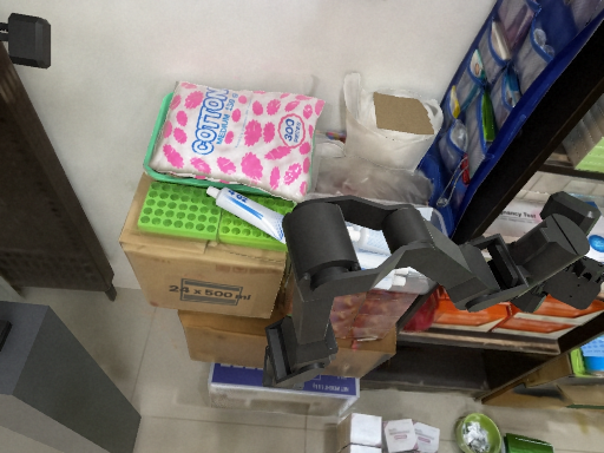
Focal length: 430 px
(1) How far is the spot at column 493, row 296 from where the picture was taken?
Solution: 0.505 m
(2) Does the spot at column 242, row 201 fall at a range of less than 0.6 m from the camera?
Solution: no
(3) The green rack near column 159, row 220 is how far from the camera?
Solution: 0.773 m
(4) Please determine how far apart the spot at column 601, row 371 and the green rack near column 159, row 220 are.
Solution: 1.197 m
(5) Give me the range from the camera to the orange box near column 556, row 328.
Solution: 1.168 m
(6) Between the white bag near column 396, row 143 and the spot at column 519, row 365, how much farther out is the latter?
Solution: 0.599 m
(7) Tell me whether the brown shipping carton near column 240, row 287 is closer to the camera than the spot at column 601, row 371.
Solution: yes
